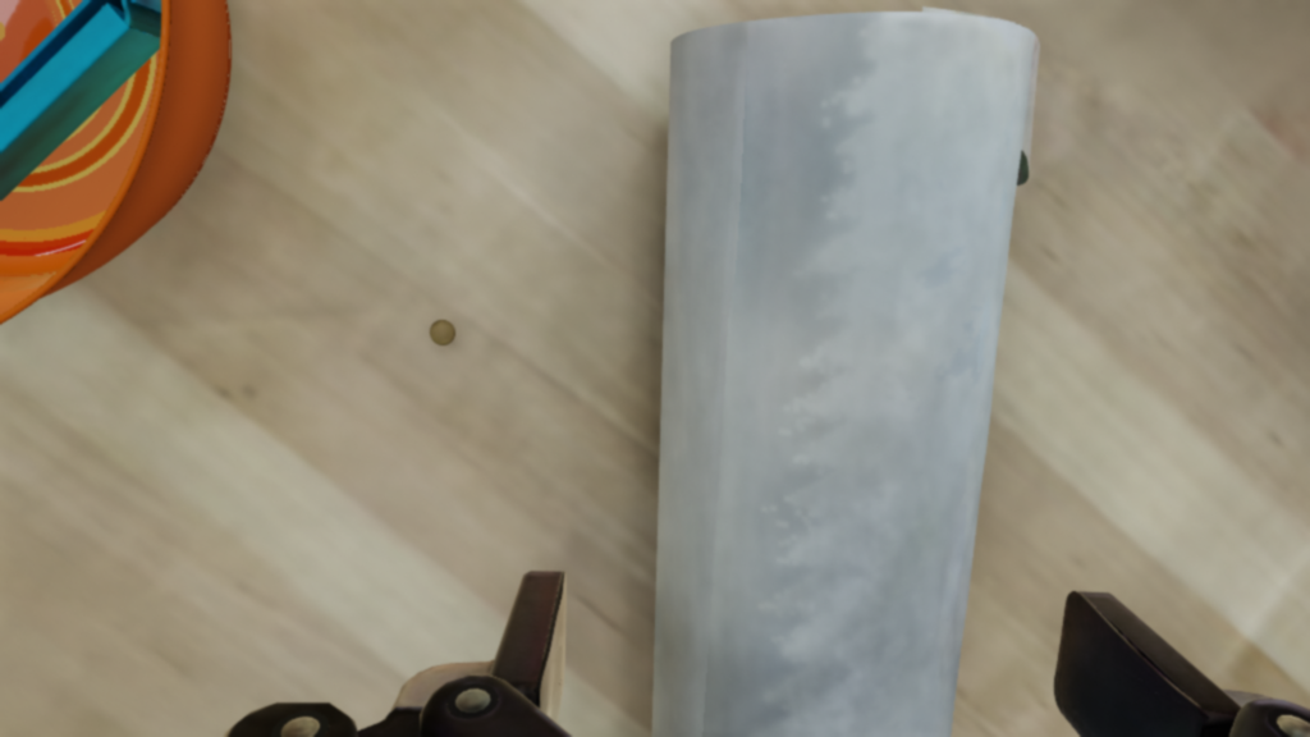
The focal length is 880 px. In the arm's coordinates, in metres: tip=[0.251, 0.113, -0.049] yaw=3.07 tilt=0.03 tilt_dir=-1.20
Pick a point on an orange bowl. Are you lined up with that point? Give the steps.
Orange bowl: pixel (58, 215)
Going straight down, the gripper lands at: (782, 550)
Gap right in the image ≈ -0.153 m
Gap up in the image ≈ 0.064 m
Image right, in the arm's axes = (cos(yaw), sin(yaw)) = (cos(3.07), sin(3.07)) = (-0.997, 0.072)
Image up, in the arm's axes = (-sin(yaw), cos(yaw)) = (-0.072, -0.997)
Move = gap right × image right + gap up × image up = -0.153 × (-0.997, 0.072) + 0.064 × (-0.072, -0.997) = (0.148, -0.075) m
New position = tip + move = (0.251, 0.113) + (0.148, -0.075) = (0.399, 0.038) m
Distance to move = √(0.148² + (-0.075)²) = 0.166 m
Lined up (within 0.02 m)? 0.166 ≥ 0.02, so no
